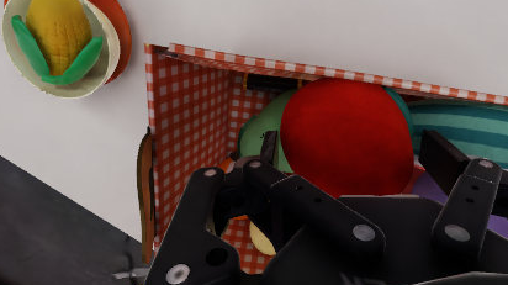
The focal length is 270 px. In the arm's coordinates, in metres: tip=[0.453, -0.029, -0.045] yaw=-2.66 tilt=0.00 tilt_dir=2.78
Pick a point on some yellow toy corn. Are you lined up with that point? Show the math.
Yellow toy corn: pixel (53, 52)
Spot straight below the gripper: (337, 116)
Gap right in the image: about -0.198 m
Gap up in the image: about 0.051 m
Image right, in the arm's axes = (cos(yaw), sin(yaw)) = (cos(-2.66), sin(-2.66)) = (-0.886, -0.463)
Image up, in the arm's axes = (-sin(yaw), cos(yaw)) = (0.463, -0.886)
Move = gap right * image right + gap up * image up = -0.198 * (-0.886, -0.463) + 0.051 * (0.463, -0.886) = (0.199, 0.046) m
Goal = tip + move = (0.453, -0.029) + (0.199, 0.046) = (0.652, 0.017) m
Length of the move = sqrt(0.199^2 + 0.046^2) = 0.204 m
Lined up (within 0.02 m)? 0.204 >= 0.02, so no
